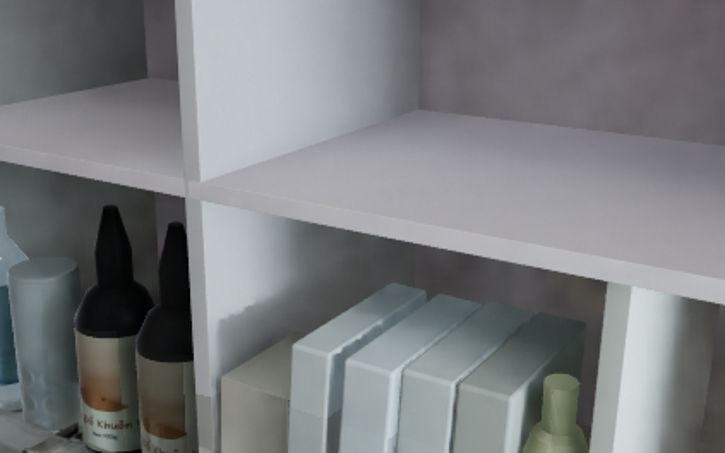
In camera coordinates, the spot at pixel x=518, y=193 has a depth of 32 cm.
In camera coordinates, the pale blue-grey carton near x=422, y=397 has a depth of 31 cm.
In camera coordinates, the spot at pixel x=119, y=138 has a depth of 40 cm.
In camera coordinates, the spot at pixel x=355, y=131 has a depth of 42 cm.
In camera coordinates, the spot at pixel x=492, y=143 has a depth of 40 cm.
